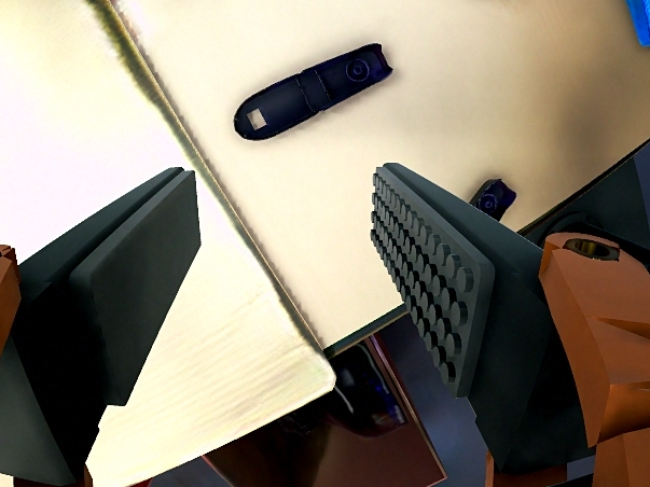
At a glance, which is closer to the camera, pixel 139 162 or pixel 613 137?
pixel 139 162

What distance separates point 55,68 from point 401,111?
228 millimetres

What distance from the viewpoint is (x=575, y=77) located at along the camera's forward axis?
276 millimetres

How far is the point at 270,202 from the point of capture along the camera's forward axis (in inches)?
10.70

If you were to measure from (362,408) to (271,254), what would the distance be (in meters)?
0.558

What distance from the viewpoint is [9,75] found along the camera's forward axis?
21.5 centimetres

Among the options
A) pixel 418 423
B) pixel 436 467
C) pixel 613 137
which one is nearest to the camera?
pixel 613 137

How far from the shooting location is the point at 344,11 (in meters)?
0.244

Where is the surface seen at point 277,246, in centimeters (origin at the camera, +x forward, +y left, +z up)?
(28.1, 3.1, -0.2)

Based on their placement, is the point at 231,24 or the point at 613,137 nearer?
the point at 231,24

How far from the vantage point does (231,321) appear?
284mm

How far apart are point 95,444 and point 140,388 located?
84 millimetres

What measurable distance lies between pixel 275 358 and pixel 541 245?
22.93 inches

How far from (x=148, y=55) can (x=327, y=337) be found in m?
0.228

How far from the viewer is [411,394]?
1.242 m

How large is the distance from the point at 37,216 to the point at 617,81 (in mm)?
455

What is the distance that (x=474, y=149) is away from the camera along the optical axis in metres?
0.281

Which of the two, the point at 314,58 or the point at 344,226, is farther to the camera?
the point at 344,226

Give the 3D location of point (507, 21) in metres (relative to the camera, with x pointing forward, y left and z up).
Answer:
(0.258, -0.130, 0.158)

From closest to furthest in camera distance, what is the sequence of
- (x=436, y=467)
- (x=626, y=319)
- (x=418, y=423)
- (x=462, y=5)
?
(x=626, y=319) < (x=462, y=5) < (x=418, y=423) < (x=436, y=467)

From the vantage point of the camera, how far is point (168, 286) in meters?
0.077

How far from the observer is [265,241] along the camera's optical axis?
27.9 centimetres

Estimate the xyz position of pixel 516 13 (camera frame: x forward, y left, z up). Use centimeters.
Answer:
(25.7, -13.9, 16.6)
